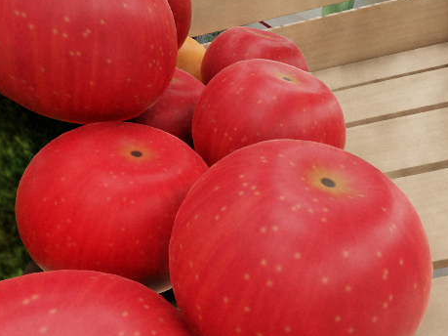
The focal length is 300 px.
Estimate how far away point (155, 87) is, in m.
0.139
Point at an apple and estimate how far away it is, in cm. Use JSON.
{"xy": [285, 294], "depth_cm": 7.0}
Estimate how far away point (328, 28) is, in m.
0.326
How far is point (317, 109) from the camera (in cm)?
14.5
